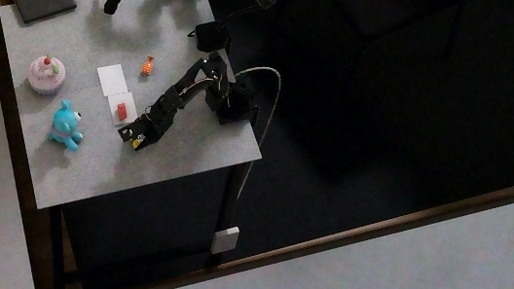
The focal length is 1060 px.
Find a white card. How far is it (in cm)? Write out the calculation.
Position in the image: (113, 100)
Opposite edges: (111, 110), (135, 105)
Size in pixels = √((135 - 111)² + (110 - 105)²) = 25 px
Actual size ≈ 6.3 cm
Depth = focal length · actual size / size in pixels = 1060 · 6.3 / 25 = 267.1 cm
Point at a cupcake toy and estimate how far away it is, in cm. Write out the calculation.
Position in the image: (51, 76)
Opposite edges: (33, 61), (60, 88)
Size in pixels = √((60 - 33)² + (88 - 61)²) = 38 px
Actual size ≈ 9.8 cm
Depth = focal length · actual size / size in pixels = 1060 · 9.8 / 38 = 273.4 cm
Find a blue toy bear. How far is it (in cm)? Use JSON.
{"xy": [59, 132], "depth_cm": 258.9}
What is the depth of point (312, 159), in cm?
347.8
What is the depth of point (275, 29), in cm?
375.5
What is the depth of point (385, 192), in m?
3.434
